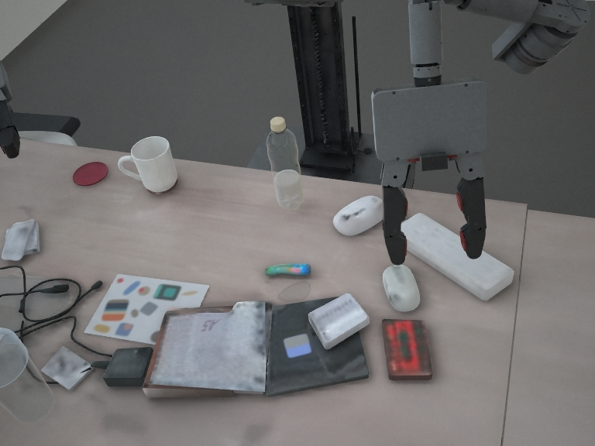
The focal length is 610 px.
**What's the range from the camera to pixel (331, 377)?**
102.0 centimetres

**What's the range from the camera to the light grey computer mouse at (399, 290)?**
111.0 centimetres

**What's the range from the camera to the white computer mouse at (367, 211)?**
126.0 centimetres

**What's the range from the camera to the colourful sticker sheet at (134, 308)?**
118.7 centimetres

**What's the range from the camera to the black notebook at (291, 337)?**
108.5 centimetres

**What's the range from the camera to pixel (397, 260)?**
104.6 centimetres

